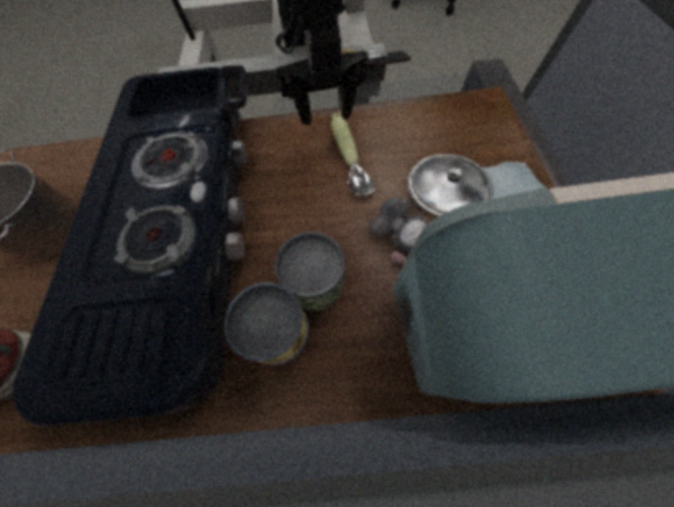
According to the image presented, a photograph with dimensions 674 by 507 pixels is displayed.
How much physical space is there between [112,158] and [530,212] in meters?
0.409

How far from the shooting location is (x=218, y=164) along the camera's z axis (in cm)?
29.8

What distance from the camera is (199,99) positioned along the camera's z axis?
395 mm

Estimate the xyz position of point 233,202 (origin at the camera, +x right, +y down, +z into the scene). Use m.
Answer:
(-0.112, -0.054, 0.284)

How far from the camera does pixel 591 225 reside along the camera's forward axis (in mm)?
135

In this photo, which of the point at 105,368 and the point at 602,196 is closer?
the point at 602,196

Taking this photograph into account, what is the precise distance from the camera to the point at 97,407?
7.57 inches

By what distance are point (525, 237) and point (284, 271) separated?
0.179 m

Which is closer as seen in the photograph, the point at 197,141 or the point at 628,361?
the point at 628,361

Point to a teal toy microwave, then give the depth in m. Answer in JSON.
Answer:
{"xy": [478, 274], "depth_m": 0.133}

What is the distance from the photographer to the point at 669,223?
0.442 feet

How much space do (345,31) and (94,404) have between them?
2.042 feet

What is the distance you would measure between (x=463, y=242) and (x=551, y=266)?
0.038m

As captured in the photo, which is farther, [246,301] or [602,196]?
[246,301]

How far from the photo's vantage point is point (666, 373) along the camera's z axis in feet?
0.349

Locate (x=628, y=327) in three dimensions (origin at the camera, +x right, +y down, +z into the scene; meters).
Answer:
(0.118, 0.030, 0.114)

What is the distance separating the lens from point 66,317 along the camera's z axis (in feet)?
0.738

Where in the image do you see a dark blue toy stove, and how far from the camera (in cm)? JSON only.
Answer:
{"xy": [161, 299], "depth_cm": 23.2}

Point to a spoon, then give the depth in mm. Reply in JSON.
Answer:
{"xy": [345, 140], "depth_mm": 354}

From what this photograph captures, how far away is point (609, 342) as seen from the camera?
0.365 feet

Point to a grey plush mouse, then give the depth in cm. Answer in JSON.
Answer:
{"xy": [405, 242], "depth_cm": 28.0}
